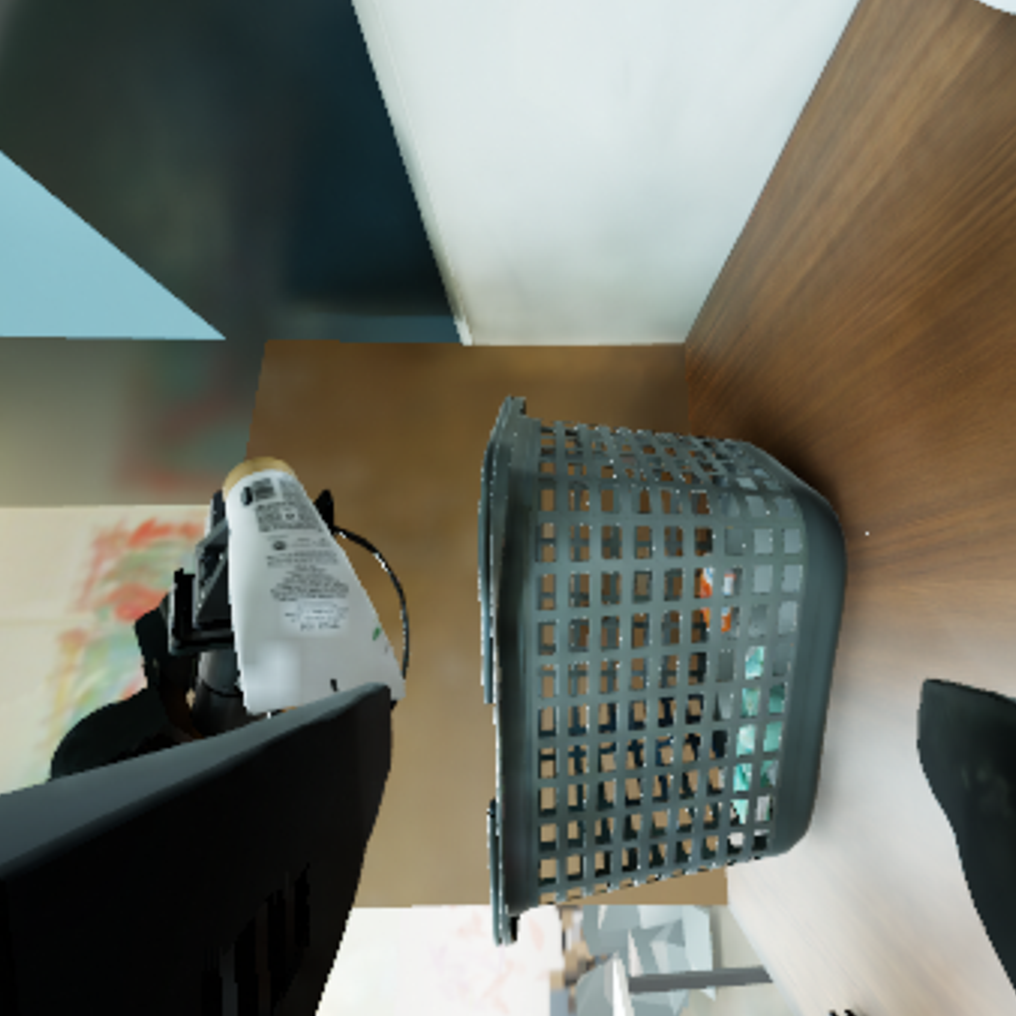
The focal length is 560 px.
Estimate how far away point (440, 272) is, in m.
0.800
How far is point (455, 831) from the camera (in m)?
0.742
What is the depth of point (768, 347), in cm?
59.7
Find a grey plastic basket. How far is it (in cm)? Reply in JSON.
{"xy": [771, 506], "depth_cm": 42.1}
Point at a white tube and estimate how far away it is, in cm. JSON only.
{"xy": [284, 593], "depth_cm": 29.1}
